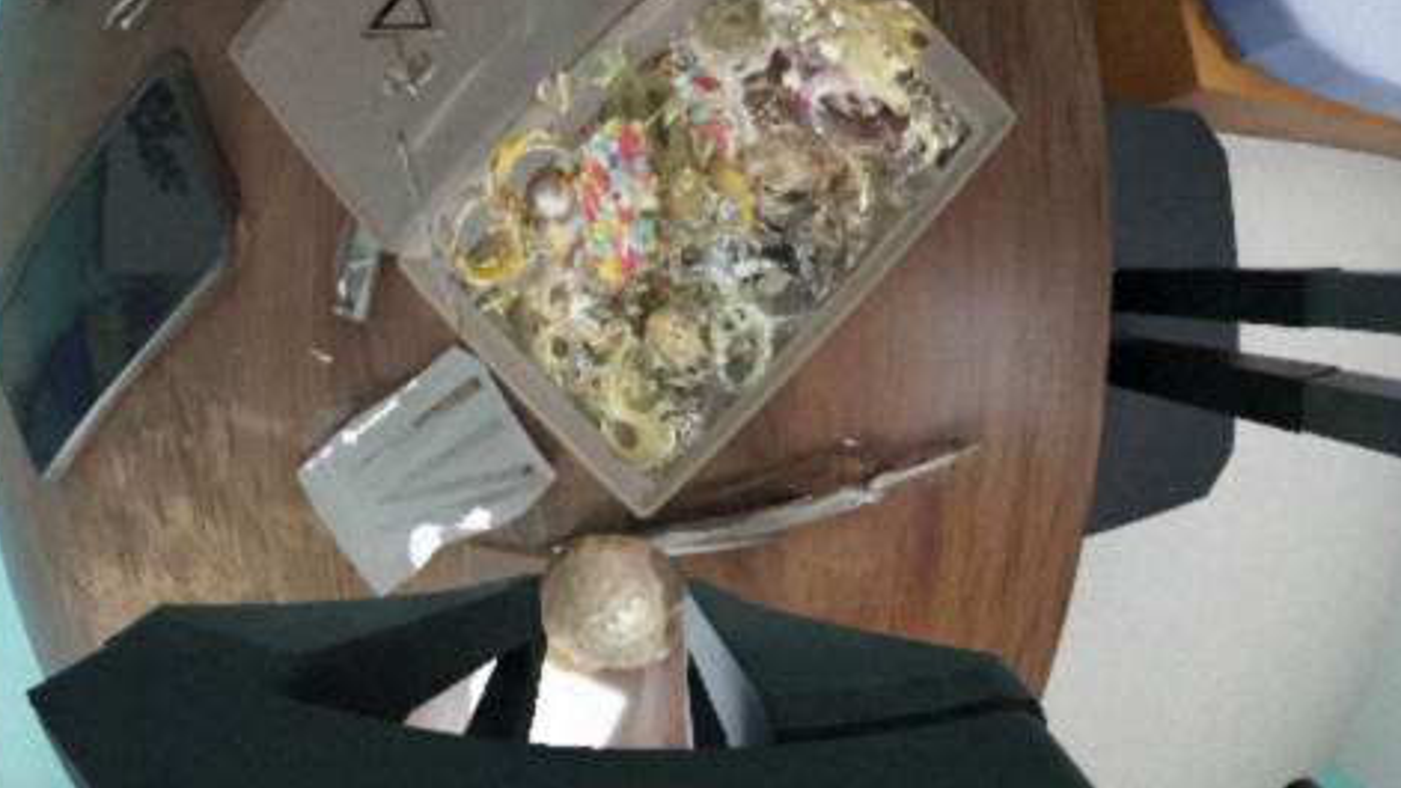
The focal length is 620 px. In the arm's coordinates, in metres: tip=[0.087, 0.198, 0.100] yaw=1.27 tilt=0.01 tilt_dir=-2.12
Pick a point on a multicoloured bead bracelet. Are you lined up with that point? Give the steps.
Multicoloured bead bracelet: pixel (611, 263)
Where the gripper would land: (634, 500)
Offset right in the image: about -0.003 m
Offset up in the image: about 0.063 m
Image right, in the arm's axes = (cos(yaw), sin(yaw)) = (cos(1.27), sin(1.27)) = (0.296, 0.955)
Image up, in the arm's axes = (-sin(yaw), cos(yaw)) = (-0.955, 0.296)
Move = offset right * image right + offset up * image up = -0.003 * (0.296, 0.955) + 0.063 * (-0.955, 0.296) = (-0.061, 0.016) m
Target = tip + move = (0.087, 0.198) + (-0.061, 0.016) = (0.026, 0.214) m
Distance to move = sqrt((-0.061)^2 + 0.016^2) = 0.063 m
Lined up (within 0.02 m)? 0.063 >= 0.02, so no
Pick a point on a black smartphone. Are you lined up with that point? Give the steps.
Black smartphone: pixel (93, 301)
Where the gripper would land: (634, 500)
Offset right in the image: about -0.196 m
Offset up in the image: about 0.057 m
Image right, in the arm's axes = (cos(yaw), sin(yaw)) = (cos(1.27), sin(1.27)) = (0.296, 0.955)
Image up, in the arm's axes = (-sin(yaw), cos(yaw)) = (-0.955, 0.296)
Move = offset right * image right + offset up * image up = -0.196 * (0.296, 0.955) + 0.057 * (-0.955, 0.296) = (-0.112, -0.170) m
Target = tip + move = (0.087, 0.198) + (-0.112, -0.170) = (-0.025, 0.028) m
Distance to move = sqrt((-0.112)^2 + (-0.170)^2) = 0.204 m
Lined up (within 0.02 m)? 0.204 >= 0.02, so no
